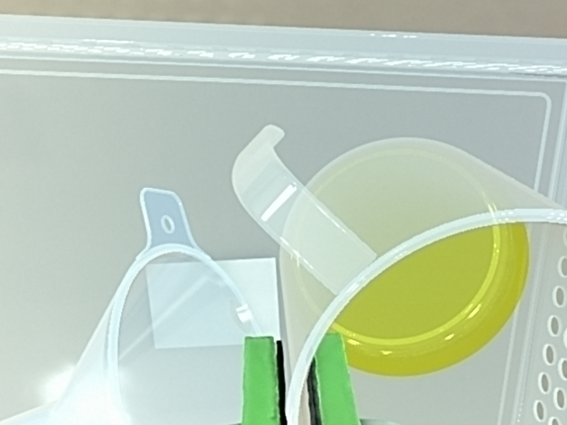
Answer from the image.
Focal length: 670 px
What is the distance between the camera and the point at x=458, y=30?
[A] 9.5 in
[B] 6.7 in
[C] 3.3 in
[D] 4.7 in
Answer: A
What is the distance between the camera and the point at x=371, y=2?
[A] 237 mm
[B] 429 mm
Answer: A
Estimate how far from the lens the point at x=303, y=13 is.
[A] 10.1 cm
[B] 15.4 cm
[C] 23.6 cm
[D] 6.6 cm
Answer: C
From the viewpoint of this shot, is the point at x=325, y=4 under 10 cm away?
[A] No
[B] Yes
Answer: A
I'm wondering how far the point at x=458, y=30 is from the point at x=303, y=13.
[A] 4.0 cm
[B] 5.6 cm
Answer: B
